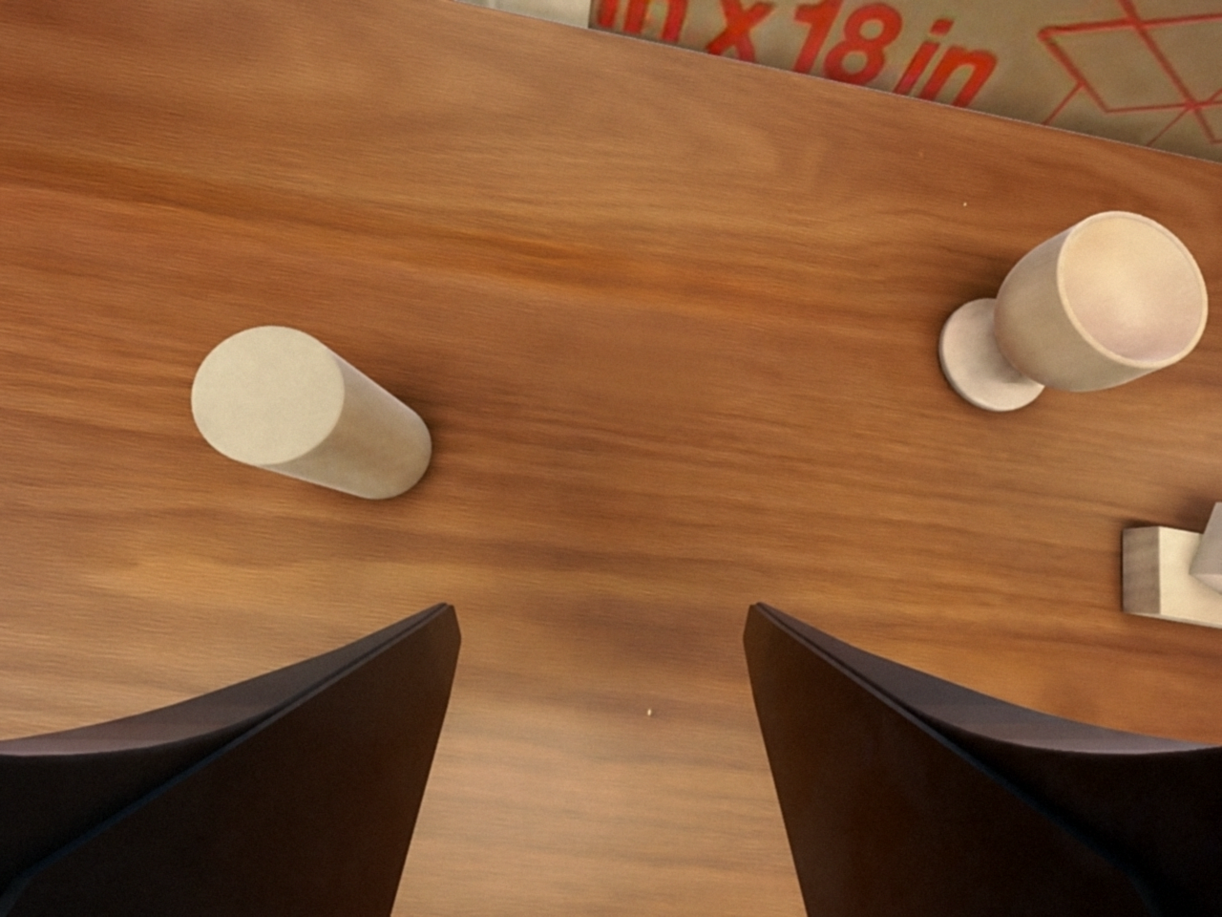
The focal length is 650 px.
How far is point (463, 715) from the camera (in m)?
0.193
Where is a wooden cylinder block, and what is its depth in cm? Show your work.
Position in the image: (292, 390)
Edges: (295, 477), (332, 350)
Size in the image = sqrt((332 - 295)^2 + (477 - 350)^2) = 132 px
Physical size ≈ 3.1 cm
Distance = focal length * physical size / size in the image = 650 * 3.1 / 132 = 15.3 cm
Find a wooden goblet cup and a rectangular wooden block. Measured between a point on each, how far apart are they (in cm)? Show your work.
Wooden goblet cup: at (1095, 317), depth ≈ 20.5 cm
Rectangular wooden block: at (1152, 590), depth ≈ 21.5 cm
Offset across the image ≈ 9.2 cm
Depth offset = 21.5 - 20.5 = 1.0 cm
Straight-line distance = sqrt(offset across the image^2 + depth offset^2) = sqrt(9.2^2 + 1.0^2) = 9.3 cm
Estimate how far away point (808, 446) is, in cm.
22.1
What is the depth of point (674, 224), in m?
0.229
